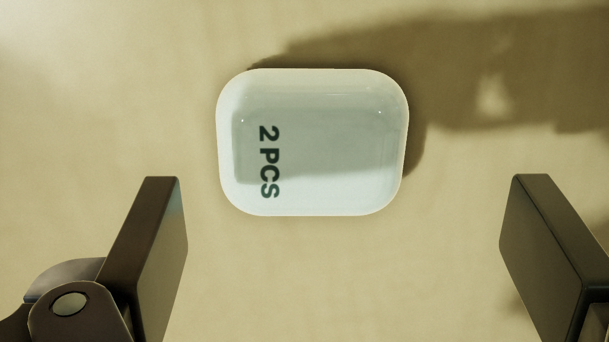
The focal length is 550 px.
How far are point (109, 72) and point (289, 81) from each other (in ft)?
0.175

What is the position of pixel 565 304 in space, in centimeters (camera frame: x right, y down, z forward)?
(4.6, 2.3, 9.6)

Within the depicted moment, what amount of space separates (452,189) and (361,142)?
4.9cm

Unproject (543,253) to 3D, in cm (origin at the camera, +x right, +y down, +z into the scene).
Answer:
(4.6, 1.6, 10.5)

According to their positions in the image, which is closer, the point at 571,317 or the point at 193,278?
the point at 571,317

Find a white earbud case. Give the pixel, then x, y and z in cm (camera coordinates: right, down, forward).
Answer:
(283, 143), at (-0.6, -0.7, 14.5)

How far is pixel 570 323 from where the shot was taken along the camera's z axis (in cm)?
9.4

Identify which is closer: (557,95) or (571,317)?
(571,317)

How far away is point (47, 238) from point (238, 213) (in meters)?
0.065

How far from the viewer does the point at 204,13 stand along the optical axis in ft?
0.486

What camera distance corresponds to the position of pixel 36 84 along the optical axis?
0.157m

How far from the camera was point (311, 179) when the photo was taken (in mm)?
151

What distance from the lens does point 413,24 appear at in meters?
0.152

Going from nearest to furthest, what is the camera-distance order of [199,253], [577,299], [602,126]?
[577,299], [602,126], [199,253]

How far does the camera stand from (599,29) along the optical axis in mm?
154

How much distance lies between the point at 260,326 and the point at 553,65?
0.135 m

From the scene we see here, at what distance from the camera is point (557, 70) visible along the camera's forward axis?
0.524 ft

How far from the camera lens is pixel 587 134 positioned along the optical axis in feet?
0.561
